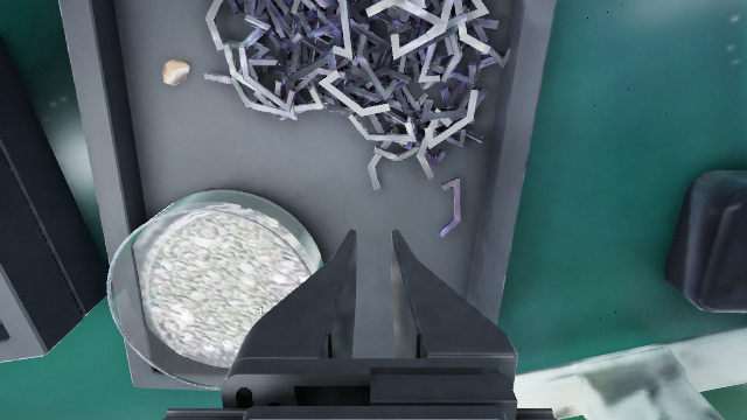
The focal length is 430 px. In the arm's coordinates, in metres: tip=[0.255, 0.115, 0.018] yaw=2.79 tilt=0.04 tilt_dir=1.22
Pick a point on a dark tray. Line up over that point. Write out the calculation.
Dark tray: at (62, 214)
Where the gripper would land: (373, 188)
Offset right in the image ≈ -0.175 m
Offset up in the image ≈ -0.015 m
Image right, in the arm's axes = (cos(yaw), sin(yaw)) = (cos(2.79), sin(2.79)) = (-0.939, 0.344)
Image up, in the arm's axes = (-sin(yaw), cos(yaw)) = (-0.344, -0.939)
Move = offset right × image right + offset up × image up = -0.175 × (-0.939, 0.344) + (-0.015) × (-0.344, -0.939) = (0.169, -0.046) m
Target = tip + move = (0.255, 0.115) + (0.169, -0.046) = (0.424, 0.069) m
Distance to move = √(0.169² + (-0.046)²) = 0.175 m
Lined up before the move (within 0.02 m)? 0.175 ≥ 0.02, so no
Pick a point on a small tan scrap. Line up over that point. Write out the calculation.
Small tan scrap: at (175, 72)
Where the gripper would land: (373, 188)
Offset right in the image ≈ -0.099 m
Offset up in the image ≈ 0.061 m
Image right, in the arm's axes = (cos(yaw), sin(yaw)) = (cos(2.79), sin(2.79)) = (-0.939, 0.344)
Image up, in the arm's axes = (-sin(yaw), cos(yaw)) = (-0.344, -0.939)
Move = offset right × image right + offset up × image up = -0.099 × (-0.939, 0.344) + 0.061 × (-0.344, -0.939) = (0.072, -0.091) m
Target = tip + move = (0.255, 0.115) + (0.072, -0.091) = (0.327, 0.024) m
Distance to move = √(0.072² + (-0.091)²) = 0.116 m
Lined up before the move (within 0.02 m)? 0.116 ≥ 0.02, so no
